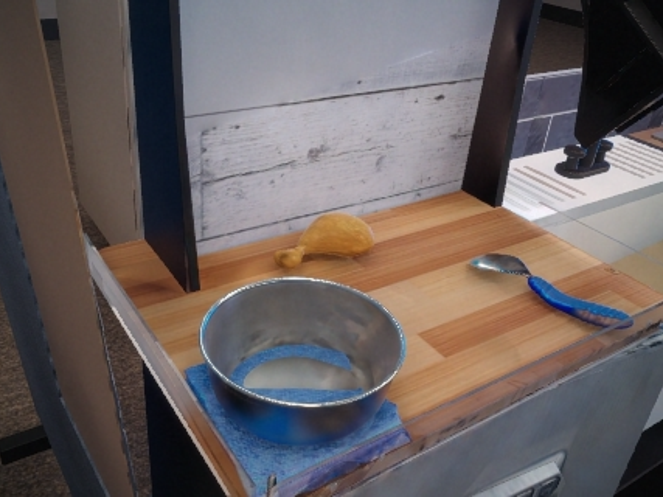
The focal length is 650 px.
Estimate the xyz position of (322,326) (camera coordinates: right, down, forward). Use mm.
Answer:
(-6, 51, 425)

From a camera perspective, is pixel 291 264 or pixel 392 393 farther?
pixel 291 264

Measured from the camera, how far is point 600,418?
0.512 m

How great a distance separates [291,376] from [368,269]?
0.159m

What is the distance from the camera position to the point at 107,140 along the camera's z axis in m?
1.269

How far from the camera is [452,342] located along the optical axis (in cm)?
45.9

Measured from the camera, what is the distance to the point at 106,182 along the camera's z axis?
53.21 inches

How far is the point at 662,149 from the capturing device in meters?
0.846

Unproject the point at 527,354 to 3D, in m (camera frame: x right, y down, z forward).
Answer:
(0.135, 0.074, 0.455)

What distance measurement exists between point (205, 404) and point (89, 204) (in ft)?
4.206

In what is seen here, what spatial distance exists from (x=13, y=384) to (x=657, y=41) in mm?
1102

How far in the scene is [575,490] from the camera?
55.7 centimetres

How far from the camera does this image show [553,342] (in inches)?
18.49

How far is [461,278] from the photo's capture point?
534mm

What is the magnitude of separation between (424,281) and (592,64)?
0.677 feet

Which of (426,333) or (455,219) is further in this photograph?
(455,219)

